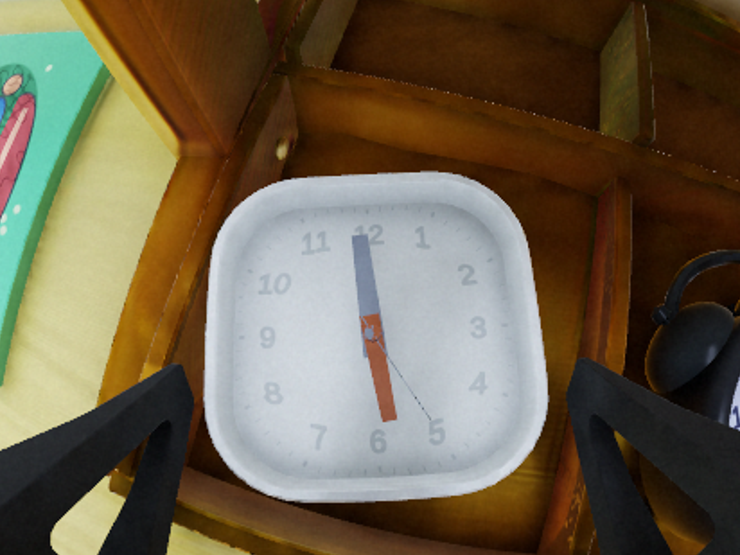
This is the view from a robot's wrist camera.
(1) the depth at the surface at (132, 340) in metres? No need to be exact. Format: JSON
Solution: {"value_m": 0.13}
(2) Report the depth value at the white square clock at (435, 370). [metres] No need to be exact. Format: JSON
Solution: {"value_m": 0.12}
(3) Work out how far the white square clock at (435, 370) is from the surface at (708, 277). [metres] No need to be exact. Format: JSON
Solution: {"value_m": 0.13}
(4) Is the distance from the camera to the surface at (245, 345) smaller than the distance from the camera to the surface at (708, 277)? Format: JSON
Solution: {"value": true}
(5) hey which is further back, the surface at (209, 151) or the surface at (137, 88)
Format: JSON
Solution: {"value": "surface at (209, 151)"}
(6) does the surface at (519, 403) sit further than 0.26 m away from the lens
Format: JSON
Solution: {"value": false}
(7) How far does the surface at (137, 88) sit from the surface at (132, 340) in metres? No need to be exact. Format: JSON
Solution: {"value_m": 0.07}
